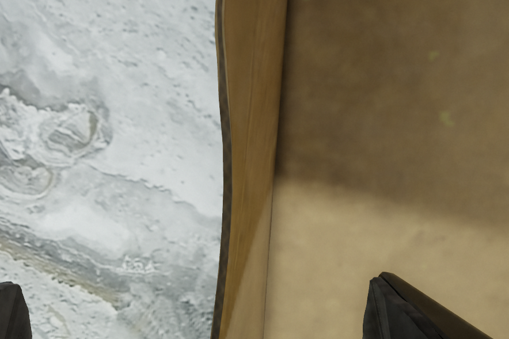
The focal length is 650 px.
Operator: How far ahead of your fingertips is pixel <307, 298>, counting only the way the gripper faces (centimeters)? Return JSON.
Robot: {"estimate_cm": 3.6}
Operator: Exercise: find the lateral displacement from the fingertips to pixel <307, 298>. In centimeters, please. Return JSON. Count left as positive.
Robot: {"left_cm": -2.5}
